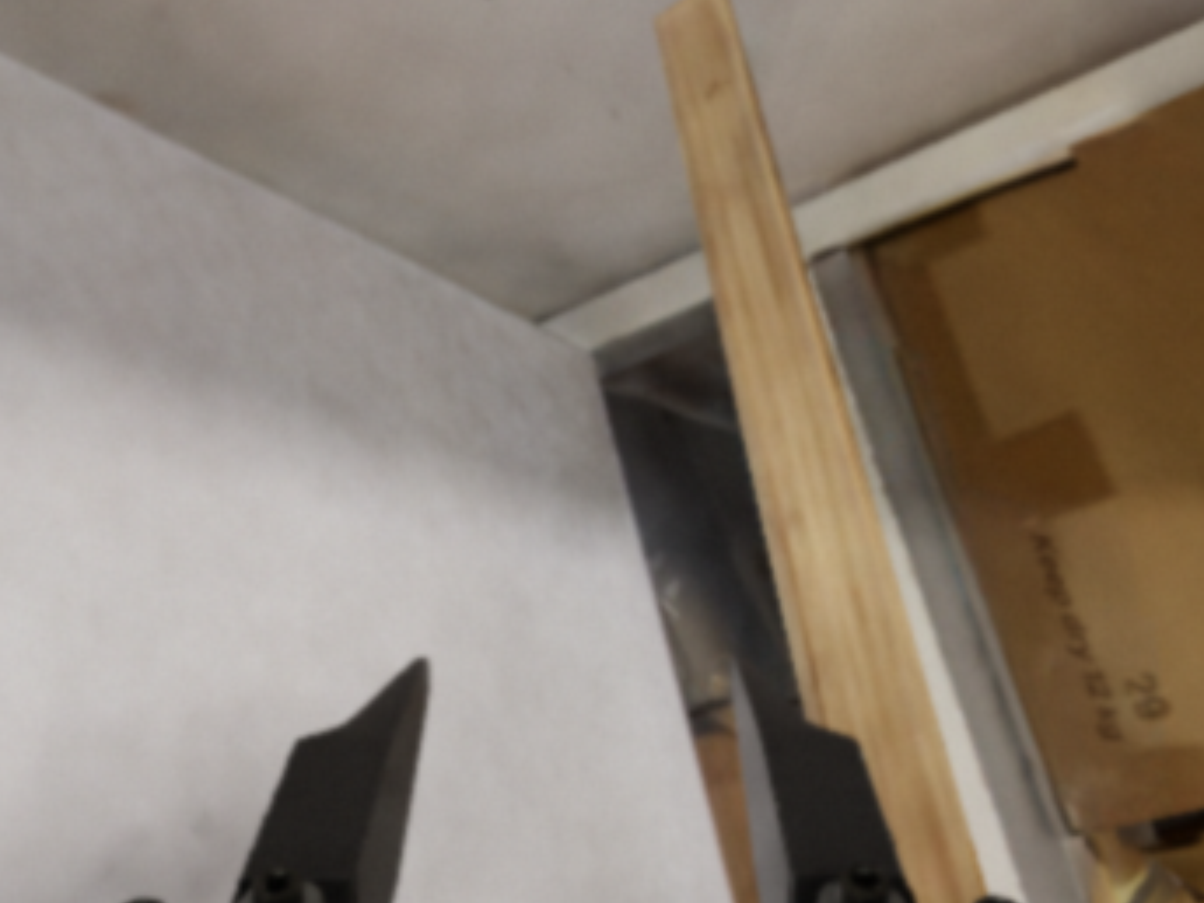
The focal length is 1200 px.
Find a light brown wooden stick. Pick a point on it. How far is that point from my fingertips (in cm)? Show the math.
Where the fingertips would meet: at (580, 670), depth ~ 19.0 cm
Light brown wooden stick: at (764, 355), depth ~ 37.0 cm
Forward = object depth - fingertip depth = 37.0 - 19.0 = 18.0 cm
Right of the fingertips ~ 5.4 cm
Down from the fingertips ~ -4.8 cm
Distance = sqrt(forward**2 + right**2 + down**2) = sqrt(18.0**2 + 5.4**2 + (-4.8)**2) = 19.4 cm
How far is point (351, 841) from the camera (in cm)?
13.5
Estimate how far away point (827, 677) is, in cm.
30.9
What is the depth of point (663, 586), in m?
0.94
